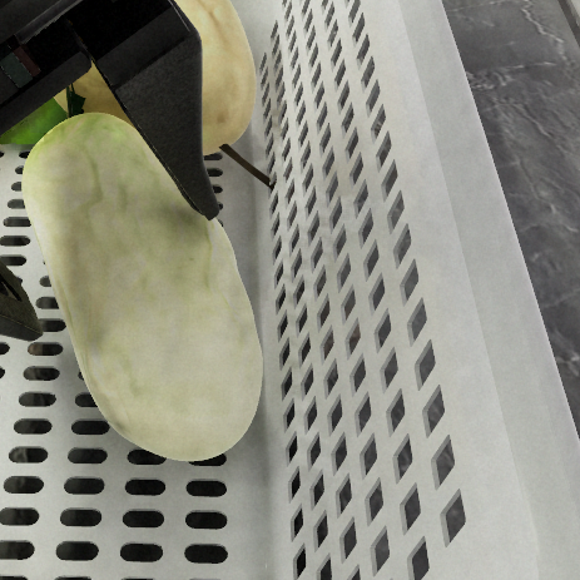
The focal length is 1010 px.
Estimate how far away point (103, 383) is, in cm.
25.1
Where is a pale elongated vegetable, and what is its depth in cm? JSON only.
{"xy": [143, 336], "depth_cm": 24.6}
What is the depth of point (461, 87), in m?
0.210
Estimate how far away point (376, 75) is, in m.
0.240
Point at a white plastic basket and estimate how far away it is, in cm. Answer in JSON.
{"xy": [502, 416], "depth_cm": 15.1}
